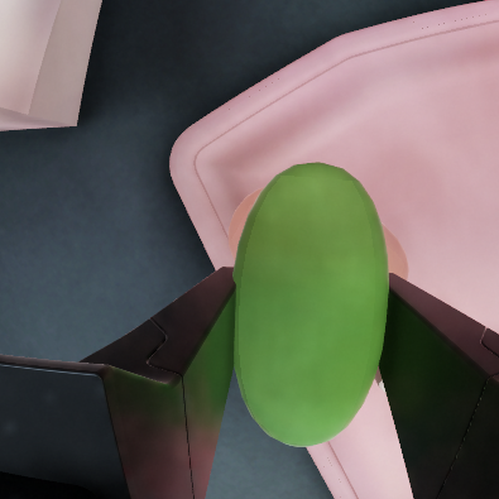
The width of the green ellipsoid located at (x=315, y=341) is 0.030 m.
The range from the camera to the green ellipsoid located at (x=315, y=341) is 0.088 m.
